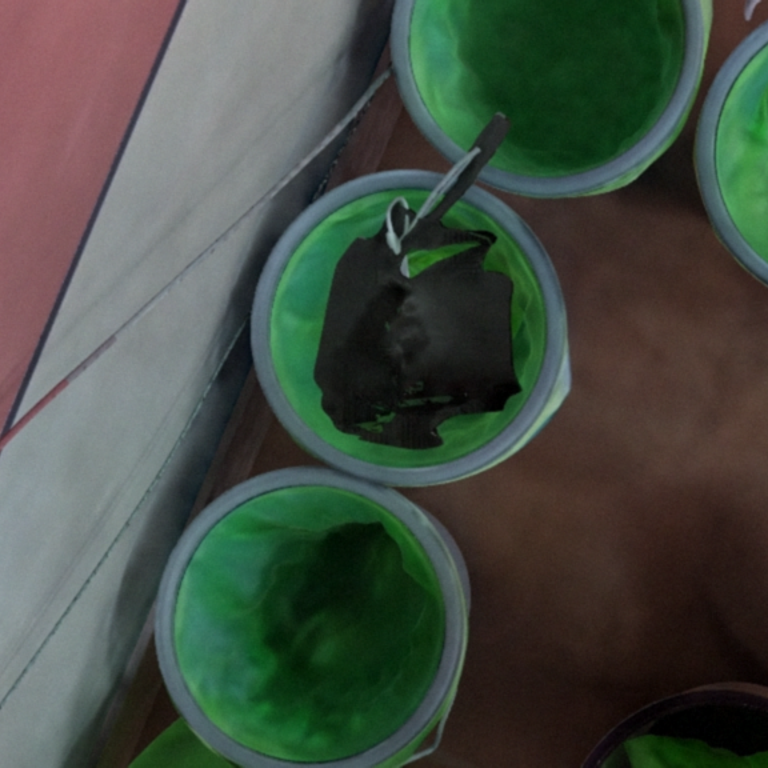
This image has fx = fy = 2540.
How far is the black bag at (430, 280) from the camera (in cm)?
211.7
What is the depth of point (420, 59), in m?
2.153
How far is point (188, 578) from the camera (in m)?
2.156
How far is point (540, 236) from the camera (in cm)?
240.9
